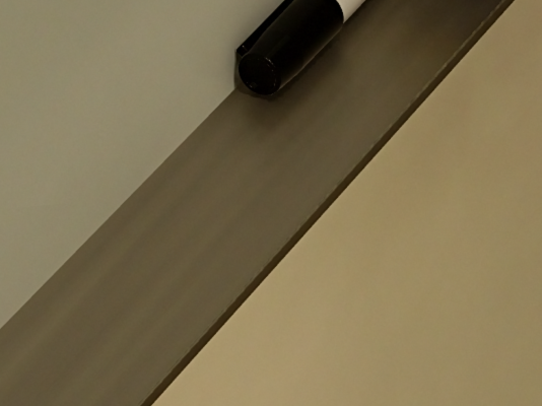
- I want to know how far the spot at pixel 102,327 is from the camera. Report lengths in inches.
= 37.4
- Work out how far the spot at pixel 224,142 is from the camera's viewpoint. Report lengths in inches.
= 40.3
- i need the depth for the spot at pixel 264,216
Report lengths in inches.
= 39.0
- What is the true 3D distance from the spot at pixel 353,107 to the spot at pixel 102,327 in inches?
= 5.2
